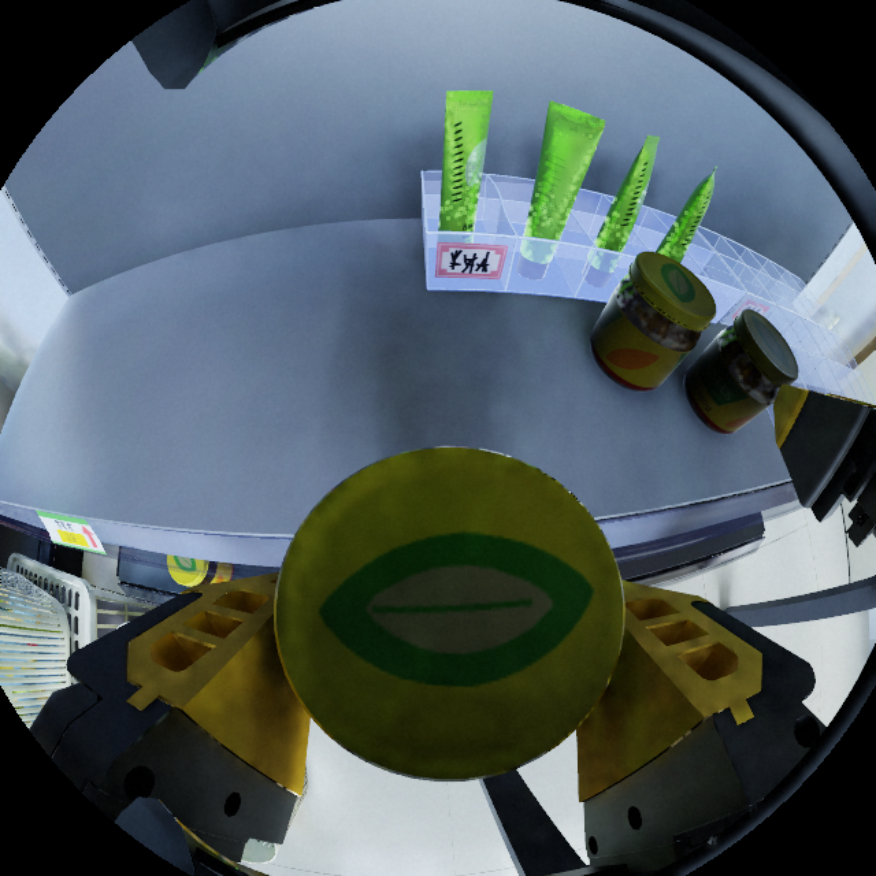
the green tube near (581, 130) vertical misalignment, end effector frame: 19.7 cm up
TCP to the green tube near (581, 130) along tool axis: 14.6 cm
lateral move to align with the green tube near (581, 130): 8.3 cm to the right
